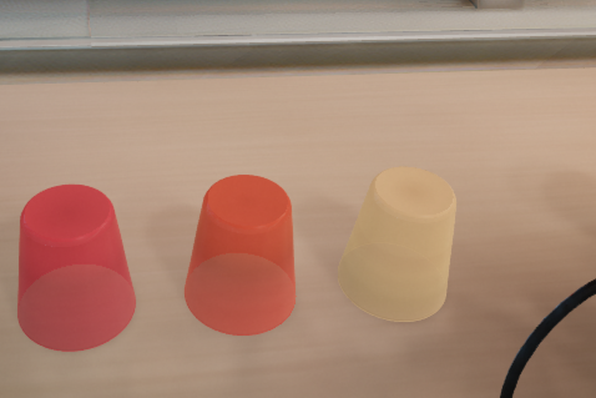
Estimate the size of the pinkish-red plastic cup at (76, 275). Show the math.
True span ≈ 10.4 cm
Edges: (76, 184), (76, 351)
Span in pixels = 351 − 184 = 167 px
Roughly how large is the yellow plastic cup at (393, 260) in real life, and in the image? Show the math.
True span ≈ 10.4 cm
Edges: (387, 320), (405, 166)
Span in pixels = √((405 − 387)² + (320 − 166)²) = 155 px
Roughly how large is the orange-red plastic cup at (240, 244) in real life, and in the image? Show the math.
True span ≈ 10.3 cm
Edges: (240, 174), (240, 335)
Span in pixels = 335 − 174 = 161 px
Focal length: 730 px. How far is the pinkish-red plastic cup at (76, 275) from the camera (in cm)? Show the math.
Depth = focal length × true span / span in pixels = 730 × 10.4 / 167 = 45.5 cm
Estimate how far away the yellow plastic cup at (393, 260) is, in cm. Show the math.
Depth = focal length × true span / span in pixels = 730 × 10.4 / 155 = 49.0 cm
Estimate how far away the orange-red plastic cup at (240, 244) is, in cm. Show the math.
Depth = focal length × true span / span in pixels = 730 × 10.3 / 161 = 46.7 cm
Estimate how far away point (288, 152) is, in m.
0.644
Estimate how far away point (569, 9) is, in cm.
81.5
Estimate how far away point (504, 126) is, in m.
0.698
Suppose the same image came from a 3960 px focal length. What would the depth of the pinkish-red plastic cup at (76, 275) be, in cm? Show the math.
Depth = focal length × true span / span in pixels = 3960 × 10.4 / 167 = 246.6 cm
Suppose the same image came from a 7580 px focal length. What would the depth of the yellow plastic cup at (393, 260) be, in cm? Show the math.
Depth = focal length × true span / span in pixels = 7580 × 10.4 / 155 = 508.6 cm
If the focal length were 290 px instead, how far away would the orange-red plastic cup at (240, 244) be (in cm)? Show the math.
Depth = focal length × true span / span in pixels = 290 × 10.3 / 161 = 18.6 cm
